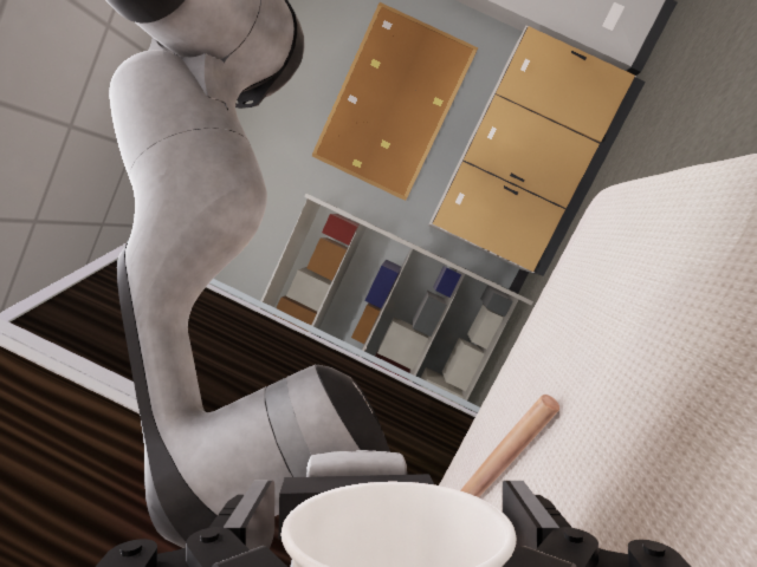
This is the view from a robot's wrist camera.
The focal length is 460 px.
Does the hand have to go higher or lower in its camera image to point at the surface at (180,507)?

down

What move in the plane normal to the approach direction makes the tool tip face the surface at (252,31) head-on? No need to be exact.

5 inches left, 12 inches up

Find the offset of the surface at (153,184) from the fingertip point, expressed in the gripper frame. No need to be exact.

7 inches left, 6 inches up, 8 inches forward

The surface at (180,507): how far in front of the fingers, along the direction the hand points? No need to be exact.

~6 inches

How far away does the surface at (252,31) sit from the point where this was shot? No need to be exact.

~16 inches

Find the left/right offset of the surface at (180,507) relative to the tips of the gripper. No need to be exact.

6 inches left

